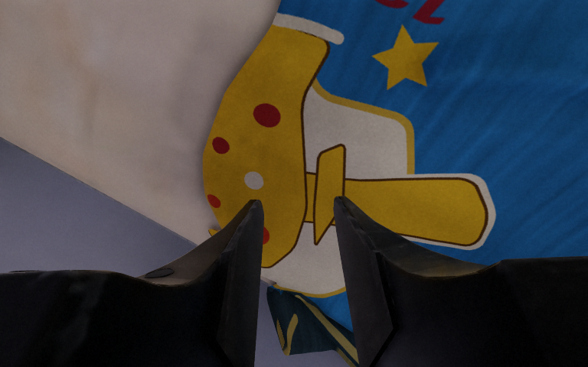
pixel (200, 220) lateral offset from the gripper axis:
Left 3.1 in.
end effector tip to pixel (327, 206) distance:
2.9 in.
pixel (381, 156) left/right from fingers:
Right 2.0 in.
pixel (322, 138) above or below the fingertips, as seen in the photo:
Above.
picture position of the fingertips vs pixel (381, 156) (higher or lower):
Lower.
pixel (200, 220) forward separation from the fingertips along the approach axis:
2.1 in.
